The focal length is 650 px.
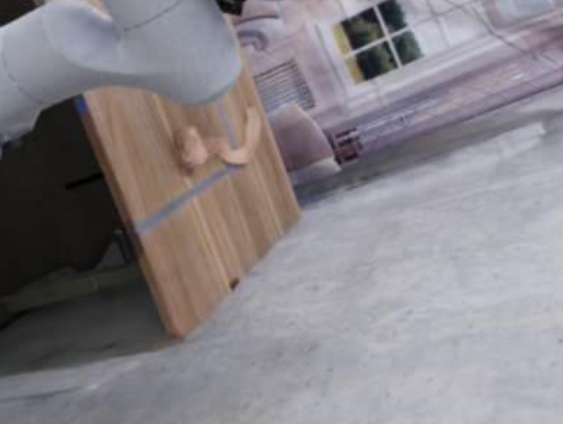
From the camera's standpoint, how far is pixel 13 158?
2050 mm

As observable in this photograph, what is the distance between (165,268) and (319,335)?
1.105ft

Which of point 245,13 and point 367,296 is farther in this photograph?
point 245,13

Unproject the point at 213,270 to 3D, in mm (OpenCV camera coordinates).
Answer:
(-142, 120, 1340)

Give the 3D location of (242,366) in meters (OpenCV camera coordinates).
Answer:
(-0.061, 0.237, 1.005)

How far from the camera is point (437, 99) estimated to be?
1.670 metres

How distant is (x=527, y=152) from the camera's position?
1662mm

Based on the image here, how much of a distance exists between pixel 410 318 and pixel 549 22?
942 mm

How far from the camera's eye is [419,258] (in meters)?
1.190

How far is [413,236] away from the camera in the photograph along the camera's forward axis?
1.326m

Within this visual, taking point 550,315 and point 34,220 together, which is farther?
point 34,220

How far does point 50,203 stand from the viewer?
7.052 feet

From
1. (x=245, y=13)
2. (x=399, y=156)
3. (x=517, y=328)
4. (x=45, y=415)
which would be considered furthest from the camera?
(x=399, y=156)

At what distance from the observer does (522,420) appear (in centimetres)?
64.7

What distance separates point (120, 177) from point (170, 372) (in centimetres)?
34.8

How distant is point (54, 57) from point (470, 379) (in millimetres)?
594

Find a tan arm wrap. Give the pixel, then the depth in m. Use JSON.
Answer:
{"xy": [189, 146], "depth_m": 1.292}

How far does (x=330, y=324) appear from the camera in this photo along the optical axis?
1042mm
